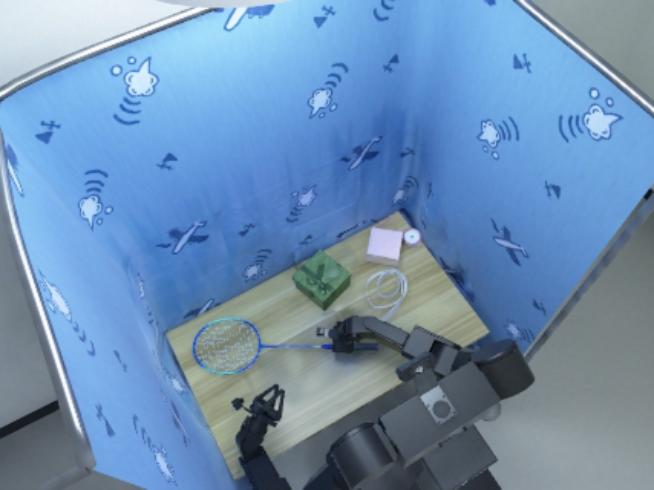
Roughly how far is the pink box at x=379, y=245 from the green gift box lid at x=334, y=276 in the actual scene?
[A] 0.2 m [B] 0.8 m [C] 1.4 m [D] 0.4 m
A
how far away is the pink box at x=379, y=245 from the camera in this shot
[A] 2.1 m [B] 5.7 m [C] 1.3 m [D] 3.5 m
A
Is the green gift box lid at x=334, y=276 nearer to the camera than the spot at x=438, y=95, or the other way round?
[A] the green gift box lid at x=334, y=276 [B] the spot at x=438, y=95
B
